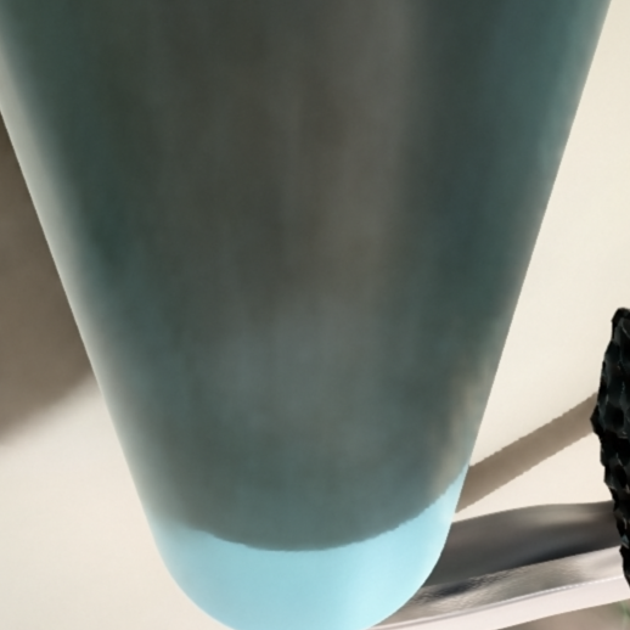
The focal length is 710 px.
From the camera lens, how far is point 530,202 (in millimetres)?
79

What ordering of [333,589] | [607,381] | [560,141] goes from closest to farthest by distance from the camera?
1. [560,141]
2. [607,381]
3. [333,589]

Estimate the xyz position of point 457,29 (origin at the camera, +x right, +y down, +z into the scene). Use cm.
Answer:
(1.1, -2.1, 5.3)

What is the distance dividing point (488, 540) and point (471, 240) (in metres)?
0.233

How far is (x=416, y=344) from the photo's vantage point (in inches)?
3.28

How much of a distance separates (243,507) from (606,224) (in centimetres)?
16.3

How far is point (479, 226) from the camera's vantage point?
0.073 meters

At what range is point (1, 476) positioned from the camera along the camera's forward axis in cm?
18.4

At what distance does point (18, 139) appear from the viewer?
2.89 inches

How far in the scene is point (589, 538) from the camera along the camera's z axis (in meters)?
0.267

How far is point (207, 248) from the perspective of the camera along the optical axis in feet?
0.219

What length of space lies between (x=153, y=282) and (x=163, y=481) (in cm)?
5.1

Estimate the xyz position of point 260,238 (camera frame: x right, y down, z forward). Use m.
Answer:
(-0.005, -0.007, 0.065)

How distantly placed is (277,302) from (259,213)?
0.040ft

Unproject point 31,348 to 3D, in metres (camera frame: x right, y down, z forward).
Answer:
(-0.063, 0.007, 0.158)

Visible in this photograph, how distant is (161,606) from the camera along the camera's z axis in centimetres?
27.4

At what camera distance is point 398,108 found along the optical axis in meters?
0.056

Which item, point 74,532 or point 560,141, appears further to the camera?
point 74,532

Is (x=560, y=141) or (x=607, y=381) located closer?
(x=560, y=141)

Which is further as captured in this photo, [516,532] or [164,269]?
[516,532]

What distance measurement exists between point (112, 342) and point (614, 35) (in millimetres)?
142

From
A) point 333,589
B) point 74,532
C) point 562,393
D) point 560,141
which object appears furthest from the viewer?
point 562,393

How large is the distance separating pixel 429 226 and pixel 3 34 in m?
0.041
